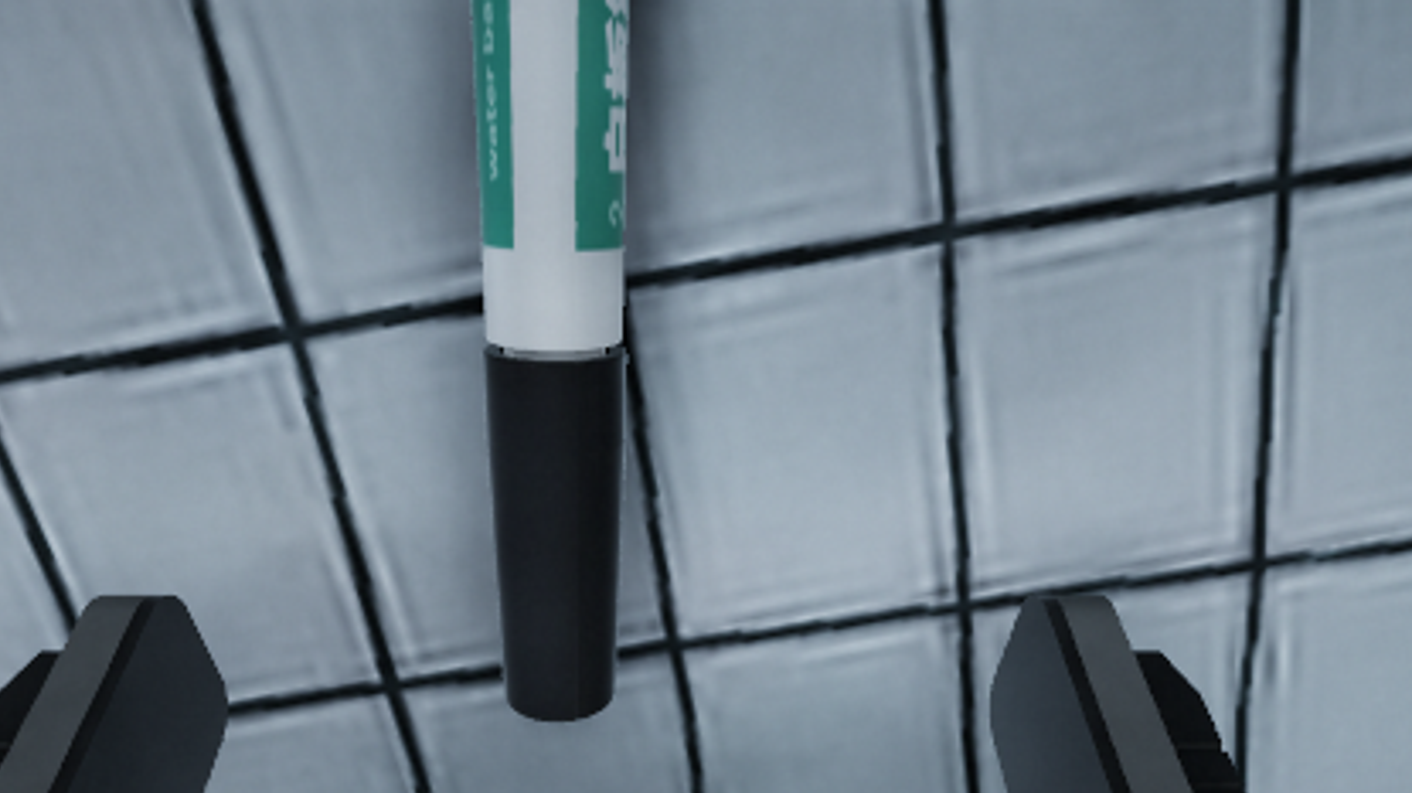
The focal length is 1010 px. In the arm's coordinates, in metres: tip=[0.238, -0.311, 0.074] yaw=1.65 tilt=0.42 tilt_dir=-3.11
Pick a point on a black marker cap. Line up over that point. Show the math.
Black marker cap: pixel (546, 529)
Going straight down, the gripper lands at: (609, 583)
Gap right in the image ≈ -0.006 m
Gap up in the image ≈ 0.009 m
Image right, in the arm's axes = (cos(yaw), sin(yaw)) = (cos(1.65), sin(1.65)) = (-0.079, 0.997)
Image up, in the arm's axes = (-sin(yaw), cos(yaw)) = (-0.997, -0.079)
Move = gap right × image right + gap up × image up = -0.006 × (-0.079, 0.997) + 0.009 × (-0.997, -0.079) = (-0.008, -0.007) m
Target = tip + move = (0.238, -0.311) + (-0.008, -0.007) = (0.230, -0.318) m
Distance to move = √((-0.008)² + (-0.007)²) = 0.011 m
Already lined up (within 0.02 m)? 0.011 < 0.02, so yes
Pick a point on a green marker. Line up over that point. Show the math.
Green marker: pixel (576, 45)
Going straight down, the gripper lands at: (609, 583)
Gap right in the image ≈ -0.003 m
Gap up in the image ≈ 0.056 m
Image right, in the arm's axes = (cos(yaw), sin(yaw)) = (cos(1.65), sin(1.65)) = (-0.079, 0.997)
Image up, in the arm's axes = (-sin(yaw), cos(yaw)) = (-0.997, -0.079)
Move = gap right × image right + gap up × image up = -0.003 × (-0.079, 0.997) + 0.056 × (-0.997, -0.079) = (-0.056, -0.007) m
Target = tip + move = (0.238, -0.311) + (-0.056, -0.007) = (0.182, -0.318) m
Distance to move = √((-0.056)² + (-0.007)²) = 0.056 m
Already lined up (within 0.02 m)? 0.056 ≥ 0.02, so no
